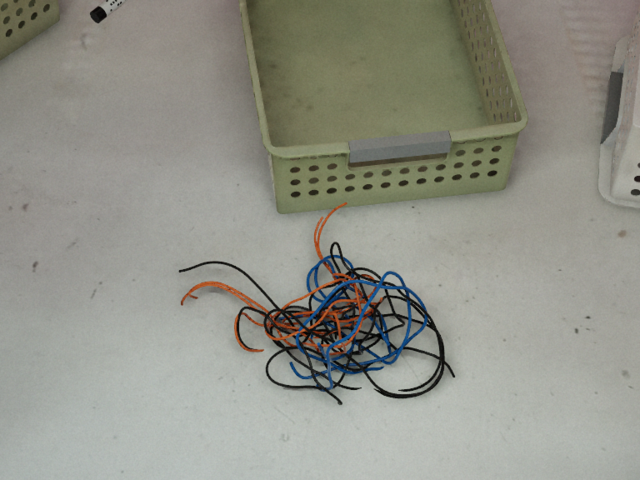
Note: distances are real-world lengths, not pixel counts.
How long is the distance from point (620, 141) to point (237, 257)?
32.5 cm

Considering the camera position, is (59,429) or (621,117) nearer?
(59,429)

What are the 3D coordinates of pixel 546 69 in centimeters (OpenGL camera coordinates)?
(20.1, 15.2, -124.2)

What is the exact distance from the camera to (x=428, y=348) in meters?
1.05

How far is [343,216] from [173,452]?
0.25 m

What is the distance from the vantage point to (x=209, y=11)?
1.29m

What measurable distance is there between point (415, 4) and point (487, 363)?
0.40 metres

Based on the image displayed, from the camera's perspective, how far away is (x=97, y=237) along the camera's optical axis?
44.09 inches

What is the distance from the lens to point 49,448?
995 millimetres

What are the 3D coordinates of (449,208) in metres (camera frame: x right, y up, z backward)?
(0.106, 0.026, -1.139)

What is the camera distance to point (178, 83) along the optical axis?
1.23 meters

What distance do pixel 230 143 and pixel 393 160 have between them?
0.459ft

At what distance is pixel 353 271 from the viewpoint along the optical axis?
100.9 centimetres

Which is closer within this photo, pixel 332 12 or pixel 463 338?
pixel 463 338

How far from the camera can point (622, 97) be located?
116.9 centimetres

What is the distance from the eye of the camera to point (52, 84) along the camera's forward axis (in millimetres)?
1231

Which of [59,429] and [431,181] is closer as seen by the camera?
[59,429]
